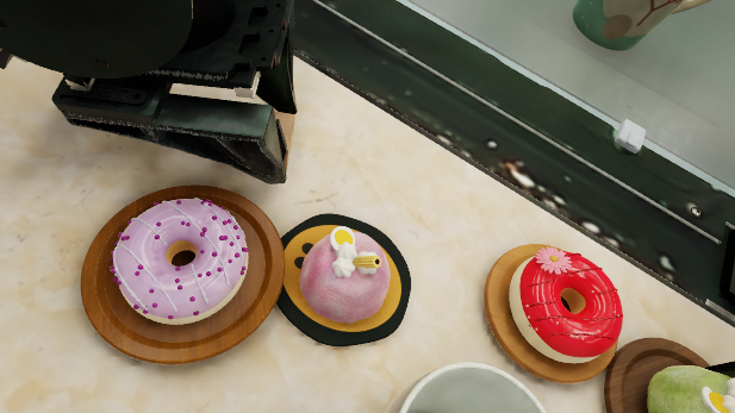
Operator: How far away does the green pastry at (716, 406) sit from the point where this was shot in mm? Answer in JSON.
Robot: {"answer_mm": 248}
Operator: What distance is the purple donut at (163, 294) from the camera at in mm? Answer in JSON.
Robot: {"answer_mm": 234}
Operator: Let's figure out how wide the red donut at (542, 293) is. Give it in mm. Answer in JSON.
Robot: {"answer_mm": 65}
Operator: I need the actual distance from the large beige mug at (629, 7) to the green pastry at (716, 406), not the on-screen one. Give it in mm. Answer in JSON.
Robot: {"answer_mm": 325}
